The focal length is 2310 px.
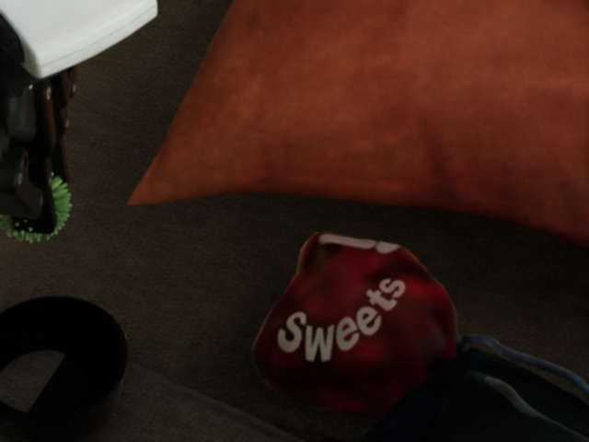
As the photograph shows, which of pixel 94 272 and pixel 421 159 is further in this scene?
pixel 94 272

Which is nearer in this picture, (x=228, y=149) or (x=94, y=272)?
(x=228, y=149)

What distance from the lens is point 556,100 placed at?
1.259 m

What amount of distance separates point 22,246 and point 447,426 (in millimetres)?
465

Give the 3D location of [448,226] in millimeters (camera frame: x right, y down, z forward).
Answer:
(93, 3, 1392)

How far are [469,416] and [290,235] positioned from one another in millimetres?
406

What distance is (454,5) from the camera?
4.215 feet

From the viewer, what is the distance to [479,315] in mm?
1344

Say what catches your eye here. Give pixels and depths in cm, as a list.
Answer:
- black measuring cup (63, 324): 131.0 cm

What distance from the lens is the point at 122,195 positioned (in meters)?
1.424

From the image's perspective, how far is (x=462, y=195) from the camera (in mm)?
1272

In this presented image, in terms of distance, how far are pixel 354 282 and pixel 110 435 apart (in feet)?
0.531

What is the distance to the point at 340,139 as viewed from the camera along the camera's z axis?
1.272m

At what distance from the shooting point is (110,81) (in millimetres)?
1477

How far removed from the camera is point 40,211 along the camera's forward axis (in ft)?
3.657

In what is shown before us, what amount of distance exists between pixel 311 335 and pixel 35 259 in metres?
0.218

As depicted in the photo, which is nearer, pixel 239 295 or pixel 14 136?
pixel 14 136

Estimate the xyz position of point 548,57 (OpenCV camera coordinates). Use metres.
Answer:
(0.139, -0.090, 1.267)
